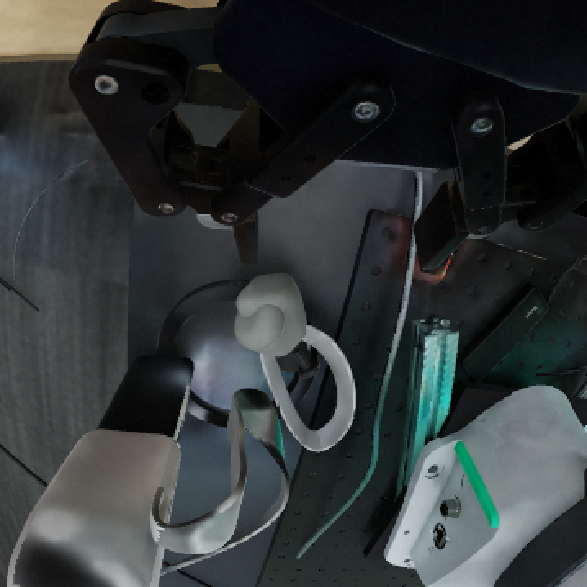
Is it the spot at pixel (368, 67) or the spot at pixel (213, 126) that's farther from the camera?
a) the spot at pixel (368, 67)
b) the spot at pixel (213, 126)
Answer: b
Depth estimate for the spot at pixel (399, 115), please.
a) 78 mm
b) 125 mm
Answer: a
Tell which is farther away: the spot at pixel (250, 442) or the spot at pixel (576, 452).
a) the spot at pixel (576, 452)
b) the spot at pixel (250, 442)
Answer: b
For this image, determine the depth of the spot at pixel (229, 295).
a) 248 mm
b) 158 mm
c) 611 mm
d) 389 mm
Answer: a
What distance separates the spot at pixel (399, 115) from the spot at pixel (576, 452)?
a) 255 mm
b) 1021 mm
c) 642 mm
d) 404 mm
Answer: a
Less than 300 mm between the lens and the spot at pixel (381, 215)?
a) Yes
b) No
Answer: a
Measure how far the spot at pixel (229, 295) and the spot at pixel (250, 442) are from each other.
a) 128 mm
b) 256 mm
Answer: a
